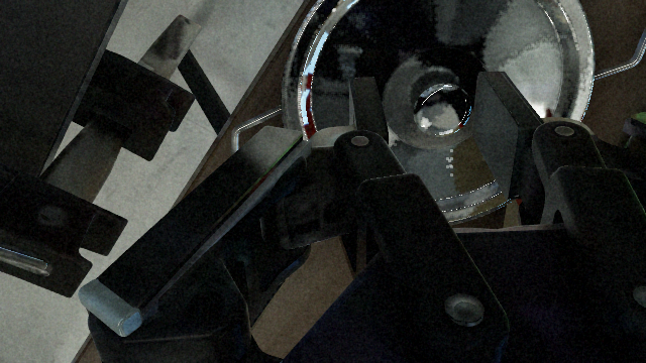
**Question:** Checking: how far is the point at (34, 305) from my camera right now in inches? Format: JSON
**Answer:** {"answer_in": 48.6}

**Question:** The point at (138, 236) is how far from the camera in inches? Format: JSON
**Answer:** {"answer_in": 44.6}

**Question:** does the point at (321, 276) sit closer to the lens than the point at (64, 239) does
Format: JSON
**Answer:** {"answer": false}

